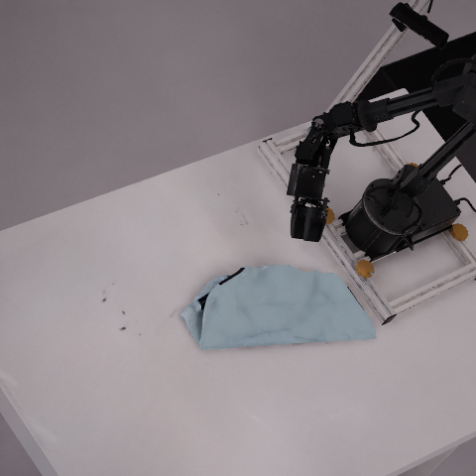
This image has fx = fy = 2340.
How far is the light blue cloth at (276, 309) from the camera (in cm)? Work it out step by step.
Real size ≈ 12.2 cm
Edge pixels: (274, 264), (279, 344)
Apparent size = √((279 − 274)² + (344 − 264)²) = 80 px
Distance from the camera = focal length × real size ÷ apparent size = 2340 × 12.2 ÷ 80 = 356.9 cm
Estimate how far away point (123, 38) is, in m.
4.672
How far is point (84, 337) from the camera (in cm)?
325.8
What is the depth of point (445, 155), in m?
3.446
